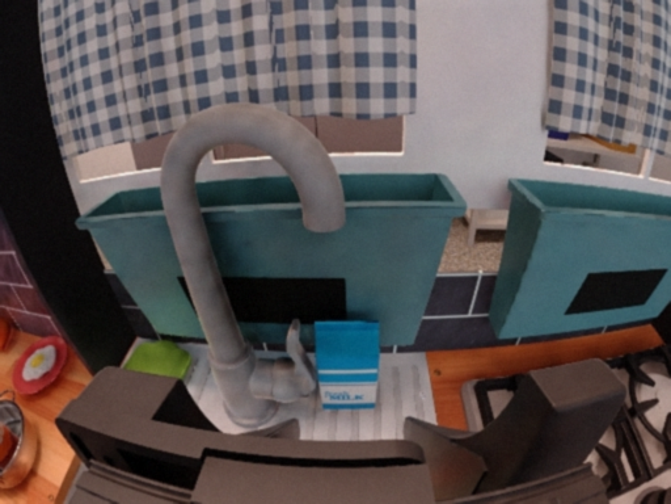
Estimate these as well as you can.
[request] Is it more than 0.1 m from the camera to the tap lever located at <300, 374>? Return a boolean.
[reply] True
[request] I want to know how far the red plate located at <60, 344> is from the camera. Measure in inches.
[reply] 11.3 in.
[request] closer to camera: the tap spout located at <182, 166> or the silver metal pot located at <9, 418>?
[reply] The tap spout.
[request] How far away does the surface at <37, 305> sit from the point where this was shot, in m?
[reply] 0.268 m.
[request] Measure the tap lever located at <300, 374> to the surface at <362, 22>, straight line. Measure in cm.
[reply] 22.6 cm.
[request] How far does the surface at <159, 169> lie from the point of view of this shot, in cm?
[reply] 21.1 cm.
